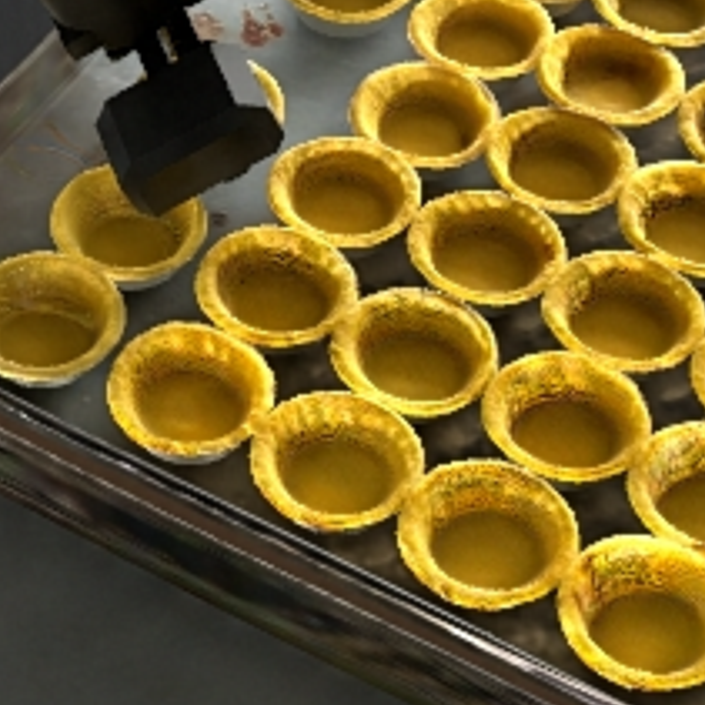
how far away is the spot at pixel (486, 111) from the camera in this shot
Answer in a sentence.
The spot at pixel (486, 111) sits about 81.4 cm away.
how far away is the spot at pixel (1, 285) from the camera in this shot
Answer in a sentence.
The spot at pixel (1, 285) sits about 73.2 cm away.
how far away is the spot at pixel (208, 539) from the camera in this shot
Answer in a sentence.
The spot at pixel (208, 539) sits about 66.3 cm away.
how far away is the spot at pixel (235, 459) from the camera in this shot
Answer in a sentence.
The spot at pixel (235, 459) sits about 70.6 cm away.
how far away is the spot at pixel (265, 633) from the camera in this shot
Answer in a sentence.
The spot at pixel (265, 633) sits about 66.9 cm away.
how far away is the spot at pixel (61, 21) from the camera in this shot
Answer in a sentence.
The spot at pixel (61, 21) sits about 69.5 cm away.
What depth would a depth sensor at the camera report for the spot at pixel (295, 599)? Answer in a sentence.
The camera is 65.8 cm from the spot at pixel (295, 599).
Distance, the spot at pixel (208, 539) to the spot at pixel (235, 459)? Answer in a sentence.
They're about 5.1 cm apart.
